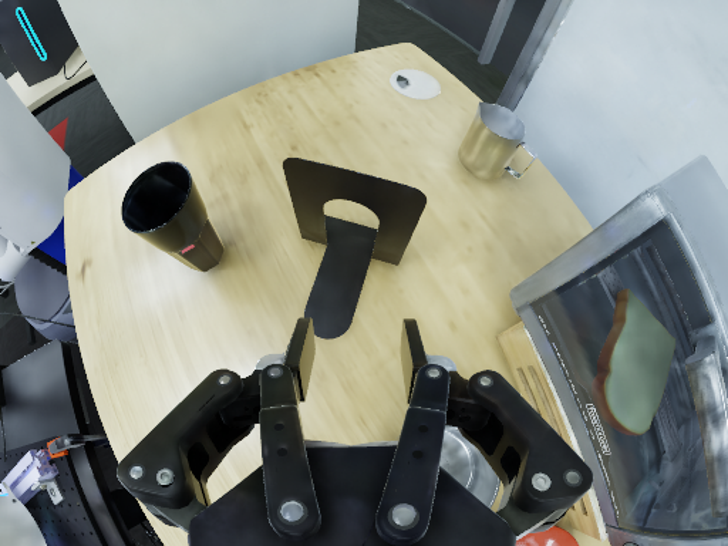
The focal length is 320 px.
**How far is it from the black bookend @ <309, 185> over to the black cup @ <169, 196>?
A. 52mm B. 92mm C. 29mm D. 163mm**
D

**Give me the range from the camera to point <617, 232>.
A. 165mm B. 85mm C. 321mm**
A

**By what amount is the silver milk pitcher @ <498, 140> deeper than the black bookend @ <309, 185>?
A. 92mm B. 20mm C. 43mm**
A

